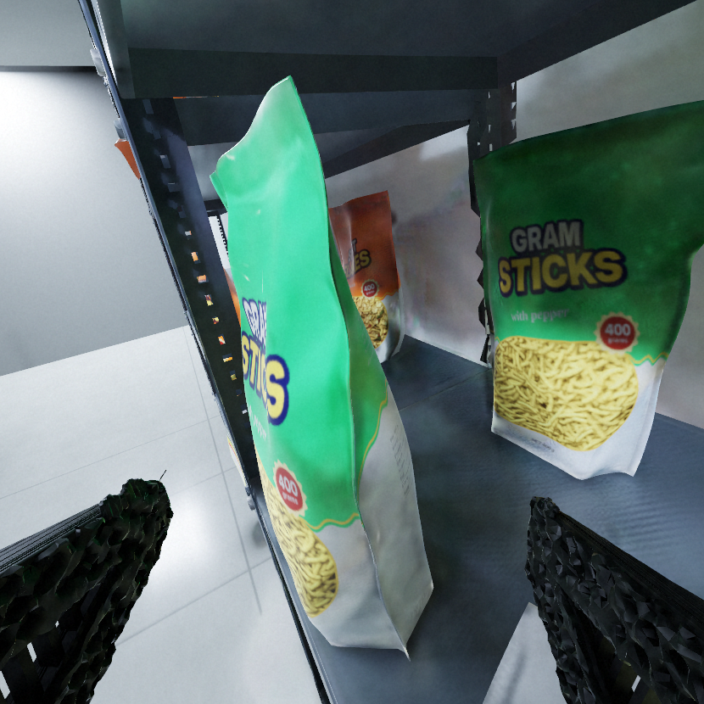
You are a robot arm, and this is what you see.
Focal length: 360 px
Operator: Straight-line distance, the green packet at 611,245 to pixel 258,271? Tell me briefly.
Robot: approx 234 millimeters
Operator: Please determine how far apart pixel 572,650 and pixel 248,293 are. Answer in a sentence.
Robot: My estimate is 195 millimeters.
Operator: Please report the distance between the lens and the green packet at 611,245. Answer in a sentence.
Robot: It's 239 millimeters away.
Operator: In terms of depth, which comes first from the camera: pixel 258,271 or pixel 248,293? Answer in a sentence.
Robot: Pixel 258,271 is nearer the lens.
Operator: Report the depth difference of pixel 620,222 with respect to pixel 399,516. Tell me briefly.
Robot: 34 millimeters more distance.
